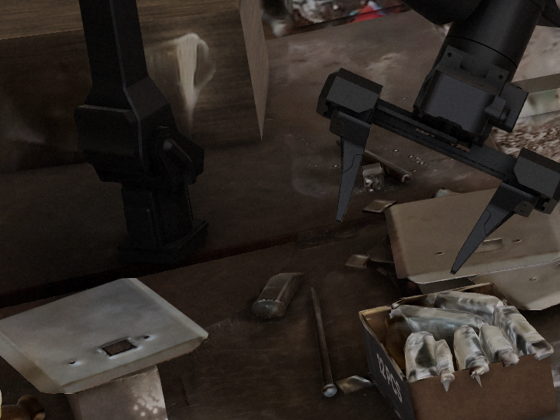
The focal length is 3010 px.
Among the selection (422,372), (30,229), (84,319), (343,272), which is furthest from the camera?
(30,229)

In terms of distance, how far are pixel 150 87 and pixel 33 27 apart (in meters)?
0.31

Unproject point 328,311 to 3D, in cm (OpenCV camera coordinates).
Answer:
(4.1, 8.7, 257.5)

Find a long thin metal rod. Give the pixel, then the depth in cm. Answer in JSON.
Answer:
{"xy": [329, 390], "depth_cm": 242.1}

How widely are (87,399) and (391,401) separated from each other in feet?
0.79

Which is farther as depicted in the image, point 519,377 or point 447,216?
point 447,216

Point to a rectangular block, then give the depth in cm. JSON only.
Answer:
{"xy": [124, 415], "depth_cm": 238.3}

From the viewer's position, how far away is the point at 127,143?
2.65 m

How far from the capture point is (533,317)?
2503mm

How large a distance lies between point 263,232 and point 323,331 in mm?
246

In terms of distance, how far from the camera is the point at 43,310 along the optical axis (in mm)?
2499

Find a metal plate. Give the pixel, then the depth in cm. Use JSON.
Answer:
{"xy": [119, 314], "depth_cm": 247.1}

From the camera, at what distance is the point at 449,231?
2582mm

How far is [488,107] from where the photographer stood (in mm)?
2097

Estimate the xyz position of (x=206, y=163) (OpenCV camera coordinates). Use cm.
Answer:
(-7.2, -4.5, 292.2)

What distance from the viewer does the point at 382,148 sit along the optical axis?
288.9 centimetres

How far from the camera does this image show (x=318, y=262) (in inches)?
105.09

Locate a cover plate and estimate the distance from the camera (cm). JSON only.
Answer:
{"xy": [518, 284], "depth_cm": 247.6}

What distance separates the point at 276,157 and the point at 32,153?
0.25 meters

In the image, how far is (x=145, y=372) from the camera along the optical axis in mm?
2374

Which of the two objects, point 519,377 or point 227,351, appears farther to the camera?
point 227,351
